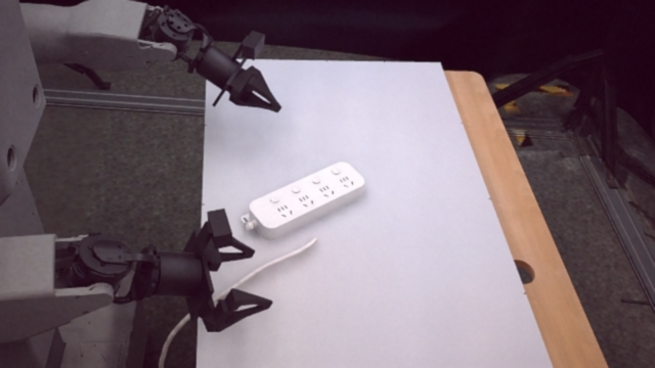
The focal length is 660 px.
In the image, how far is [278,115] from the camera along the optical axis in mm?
1265

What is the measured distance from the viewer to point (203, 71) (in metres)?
1.10

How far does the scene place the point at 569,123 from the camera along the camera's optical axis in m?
2.34

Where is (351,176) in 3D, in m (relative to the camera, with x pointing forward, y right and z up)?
(1.122, 0.041, 0.013)

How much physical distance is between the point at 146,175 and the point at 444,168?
1.11 m

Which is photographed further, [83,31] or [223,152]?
[223,152]

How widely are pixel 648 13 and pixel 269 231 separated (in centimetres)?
151.2

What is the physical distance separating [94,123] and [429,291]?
4.935 ft

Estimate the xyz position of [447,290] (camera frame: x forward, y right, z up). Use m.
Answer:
(1.011, 0.186, -0.165)

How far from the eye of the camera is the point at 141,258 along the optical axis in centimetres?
77.0

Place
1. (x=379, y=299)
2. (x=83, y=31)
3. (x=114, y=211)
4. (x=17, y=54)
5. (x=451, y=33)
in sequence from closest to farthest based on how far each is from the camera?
(x=17, y=54), (x=379, y=299), (x=83, y=31), (x=114, y=211), (x=451, y=33)

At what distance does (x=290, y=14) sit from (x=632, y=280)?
1.49m

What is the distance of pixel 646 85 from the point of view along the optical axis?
2.37m

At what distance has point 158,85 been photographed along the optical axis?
2.31 meters

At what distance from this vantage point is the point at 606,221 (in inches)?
80.86

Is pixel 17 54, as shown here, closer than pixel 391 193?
Yes

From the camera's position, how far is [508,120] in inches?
91.77

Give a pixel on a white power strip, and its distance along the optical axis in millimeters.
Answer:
[314, 188], 1093 millimeters
